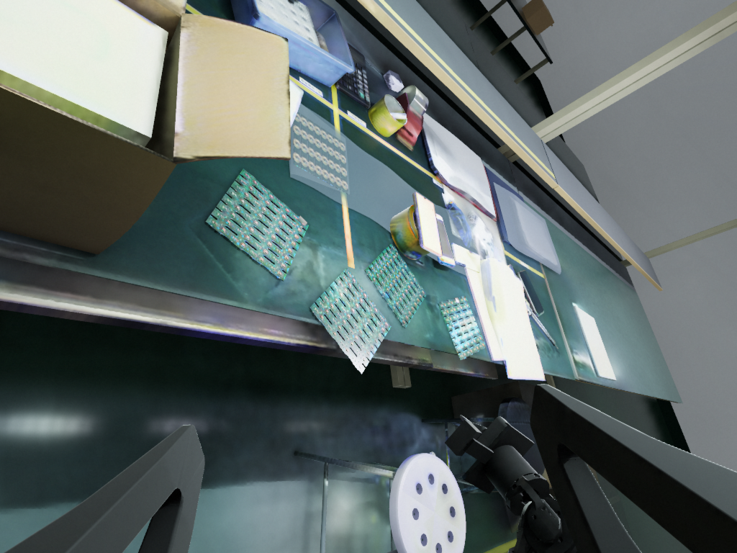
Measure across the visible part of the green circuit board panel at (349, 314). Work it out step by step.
Actual span: about 13.6 cm
Edge pixels: (328, 287), (376, 349)
Apparent span = sqrt((376 - 328)^2 + (349 - 287)^2) = 78 px
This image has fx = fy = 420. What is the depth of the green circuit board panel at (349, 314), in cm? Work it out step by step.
Distance from the camera = focal length * actual span / apparent span = 420 * 13.6 / 78 = 73.2 cm
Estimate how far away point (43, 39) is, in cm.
31.3
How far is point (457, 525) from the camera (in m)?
1.225
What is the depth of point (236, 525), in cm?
119.8
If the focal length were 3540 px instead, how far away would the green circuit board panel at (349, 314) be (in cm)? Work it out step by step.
Distance from the camera = focal length * actual span / apparent span = 3540 * 13.6 / 78 = 617.2 cm
